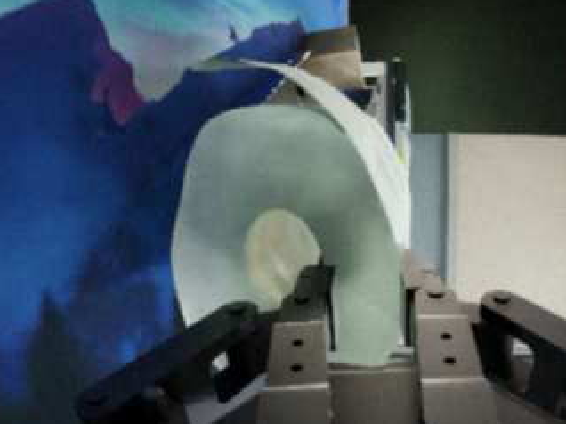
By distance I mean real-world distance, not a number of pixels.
1. What's the as-the-crow-flies distance from point (x=330, y=223) to point (x=319, y=398)?
approx 79 mm
2. Where along the depth axis is point (x=330, y=223), counting from the camera?
That's 137 mm.
3. How far do you reckon point (x=193, y=344) is from point (x=527, y=318)?
Just about 85 mm.
4. Estimate the camera's range to point (x=193, y=344).
I'd say 97 mm.
5. 130 mm: is point (x=527, y=318) farther than that from the camera?
No.
6. Kindly provide the distance between point (x=171, y=423) and point (x=178, y=136).
Best guess: 171 mm.
7. Camera distance of point (x=319, y=398)?
Somewhere near 63 mm.
